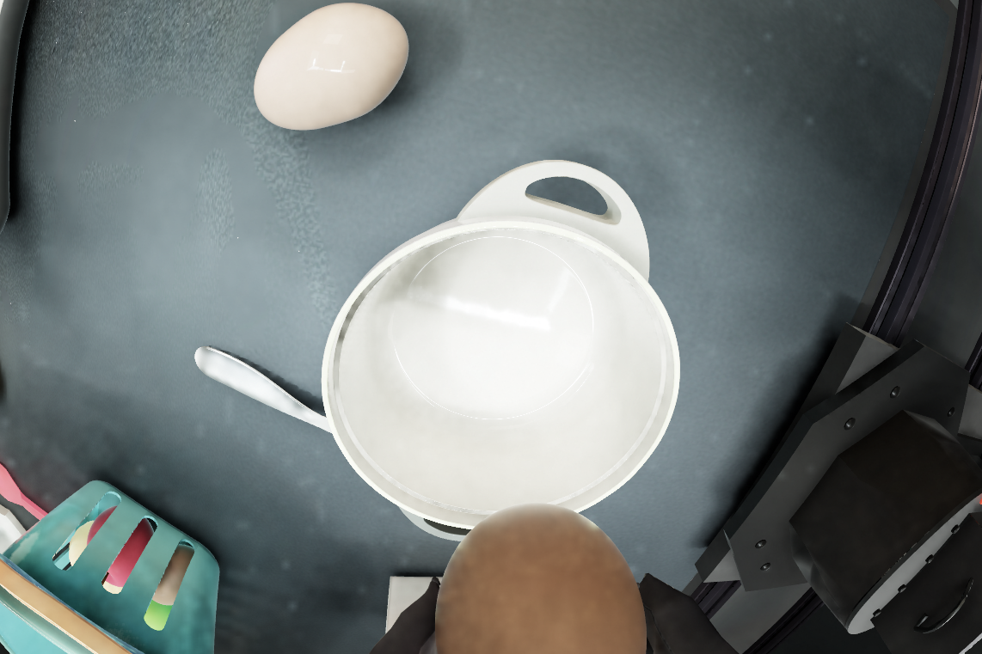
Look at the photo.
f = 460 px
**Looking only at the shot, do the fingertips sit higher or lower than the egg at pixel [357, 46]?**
lower

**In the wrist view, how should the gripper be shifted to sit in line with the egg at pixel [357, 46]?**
left 5.2 centimetres, up 13.1 centimetres

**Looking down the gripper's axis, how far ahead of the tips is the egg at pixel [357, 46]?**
6.8 centimetres

